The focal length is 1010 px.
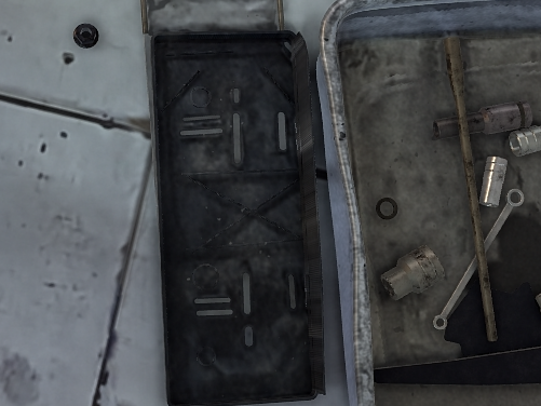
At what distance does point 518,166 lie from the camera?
0.842 metres

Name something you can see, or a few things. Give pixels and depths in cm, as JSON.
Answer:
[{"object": "black tapered strip", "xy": [515, 368], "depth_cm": 80.7}, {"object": "stained metal socket", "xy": [414, 272], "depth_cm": 78.4}, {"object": "flat black sheet", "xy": [519, 334], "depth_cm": 82.4}, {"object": "long rusty rod", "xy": [481, 257], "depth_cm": 81.2}, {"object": "black rectangular tray", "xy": [266, 222], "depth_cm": 79.8}, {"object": "dark grey socket", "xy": [519, 109], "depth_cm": 82.2}]

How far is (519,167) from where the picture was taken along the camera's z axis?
33.14 inches

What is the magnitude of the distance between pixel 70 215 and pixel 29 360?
0.113m

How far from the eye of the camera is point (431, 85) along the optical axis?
83.6 cm

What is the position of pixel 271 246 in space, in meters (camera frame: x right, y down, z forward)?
(0.001, 0.034, 0.797)

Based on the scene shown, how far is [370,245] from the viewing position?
81.3 cm

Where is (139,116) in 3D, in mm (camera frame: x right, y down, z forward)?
(-103, -68, 795)

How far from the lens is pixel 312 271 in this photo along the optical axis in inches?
30.56

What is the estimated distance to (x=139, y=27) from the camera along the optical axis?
802mm

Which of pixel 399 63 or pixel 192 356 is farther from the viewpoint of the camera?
pixel 399 63

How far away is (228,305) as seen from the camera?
0.786 m

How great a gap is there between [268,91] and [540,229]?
0.826 ft

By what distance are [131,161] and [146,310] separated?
0.117 m

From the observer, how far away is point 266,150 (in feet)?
2.639

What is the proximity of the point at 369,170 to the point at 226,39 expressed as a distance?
0.512 feet

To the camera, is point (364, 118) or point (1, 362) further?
point (364, 118)
